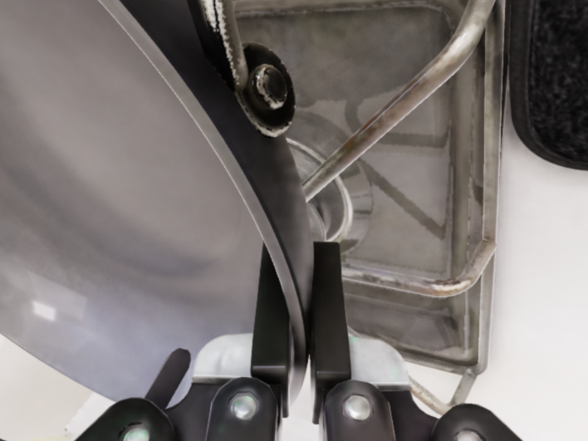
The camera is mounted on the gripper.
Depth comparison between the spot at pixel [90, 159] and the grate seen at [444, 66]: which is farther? spot at pixel [90, 159]
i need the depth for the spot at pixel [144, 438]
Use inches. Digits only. 3.3
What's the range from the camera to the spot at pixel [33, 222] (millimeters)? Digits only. 227
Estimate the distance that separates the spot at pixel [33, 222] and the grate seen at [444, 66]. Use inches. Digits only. 7.4
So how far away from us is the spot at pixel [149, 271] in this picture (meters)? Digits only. 0.214
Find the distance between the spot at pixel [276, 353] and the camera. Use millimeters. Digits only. 99
